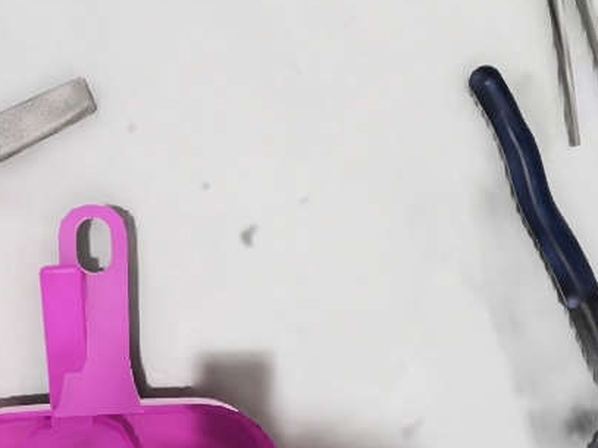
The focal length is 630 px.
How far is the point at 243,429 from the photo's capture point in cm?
22.8

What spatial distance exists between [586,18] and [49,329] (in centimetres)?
22.8

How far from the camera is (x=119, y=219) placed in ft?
0.65

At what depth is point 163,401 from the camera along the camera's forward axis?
20.9cm

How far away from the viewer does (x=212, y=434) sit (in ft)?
0.74

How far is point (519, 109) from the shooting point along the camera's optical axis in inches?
10.12

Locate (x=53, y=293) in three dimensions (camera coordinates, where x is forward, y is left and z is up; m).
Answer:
(0.188, 0.080, -0.022)

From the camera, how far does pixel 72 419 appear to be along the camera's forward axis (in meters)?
0.20

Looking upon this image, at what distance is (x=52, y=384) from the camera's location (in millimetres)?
192

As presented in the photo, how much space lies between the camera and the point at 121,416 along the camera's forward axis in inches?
8.56

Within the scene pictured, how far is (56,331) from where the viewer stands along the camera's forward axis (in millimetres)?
190

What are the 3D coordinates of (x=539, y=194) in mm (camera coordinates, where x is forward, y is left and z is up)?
(255, -83, 10)

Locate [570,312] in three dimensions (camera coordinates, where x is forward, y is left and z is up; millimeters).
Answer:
(263, -98, -35)

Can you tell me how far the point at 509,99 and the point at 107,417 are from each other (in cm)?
18.6
